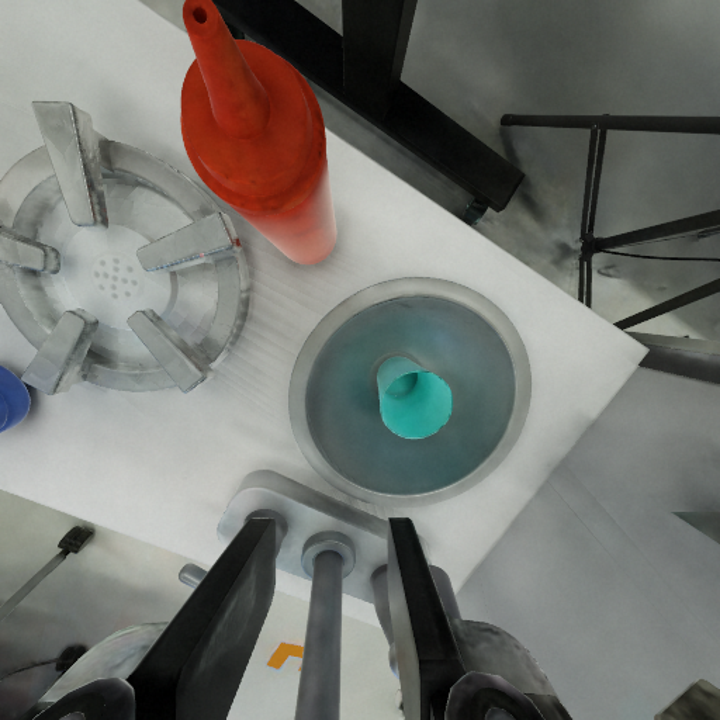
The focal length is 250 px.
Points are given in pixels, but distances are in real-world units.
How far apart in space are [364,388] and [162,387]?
14.7cm

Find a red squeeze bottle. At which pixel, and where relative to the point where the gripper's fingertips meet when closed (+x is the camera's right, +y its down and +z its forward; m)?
(311, 232), offset (-0.010, -0.102, 0.026)

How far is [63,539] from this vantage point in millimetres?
658

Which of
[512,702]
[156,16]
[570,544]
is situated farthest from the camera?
[570,544]

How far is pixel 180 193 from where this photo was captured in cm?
13.0

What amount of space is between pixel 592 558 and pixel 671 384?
11.5 cm

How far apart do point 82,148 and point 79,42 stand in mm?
63

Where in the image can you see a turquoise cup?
(415, 411)

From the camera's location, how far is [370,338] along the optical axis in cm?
21.3

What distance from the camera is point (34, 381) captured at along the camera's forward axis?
0.439 feet

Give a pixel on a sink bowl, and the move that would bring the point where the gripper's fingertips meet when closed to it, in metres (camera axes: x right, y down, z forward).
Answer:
(498, 378), offset (0.110, -0.039, 0.116)

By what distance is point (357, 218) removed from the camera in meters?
0.147

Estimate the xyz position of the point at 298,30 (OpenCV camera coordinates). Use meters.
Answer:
(-0.098, -0.527, 0.407)

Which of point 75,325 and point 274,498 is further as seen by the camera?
point 274,498

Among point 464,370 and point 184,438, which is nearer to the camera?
point 184,438

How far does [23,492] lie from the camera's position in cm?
17.6

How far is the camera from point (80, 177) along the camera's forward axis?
4.52 inches

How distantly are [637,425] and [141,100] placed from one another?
33.7 centimetres

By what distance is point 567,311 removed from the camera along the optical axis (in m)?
0.165

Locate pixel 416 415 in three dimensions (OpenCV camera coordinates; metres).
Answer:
(0.044, 0.043, 0.197)

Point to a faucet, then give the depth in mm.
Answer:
[326, 623], 132 mm
